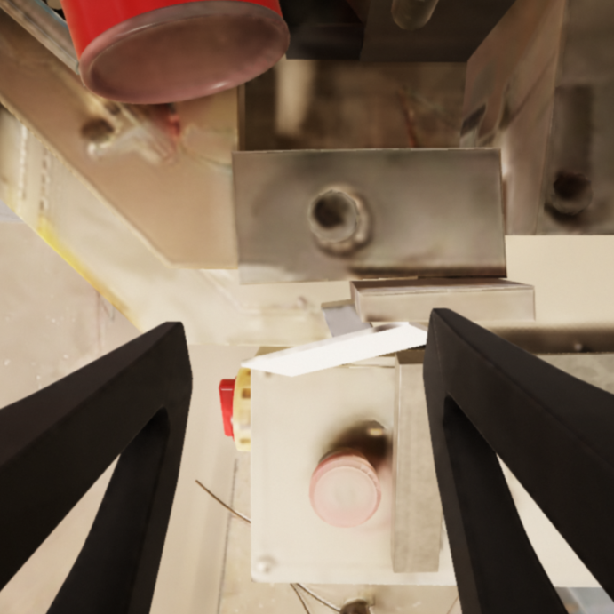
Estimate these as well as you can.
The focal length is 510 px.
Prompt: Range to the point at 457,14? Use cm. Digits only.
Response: 18.0

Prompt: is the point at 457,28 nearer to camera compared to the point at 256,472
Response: yep

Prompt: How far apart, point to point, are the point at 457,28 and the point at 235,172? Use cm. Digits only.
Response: 11.1

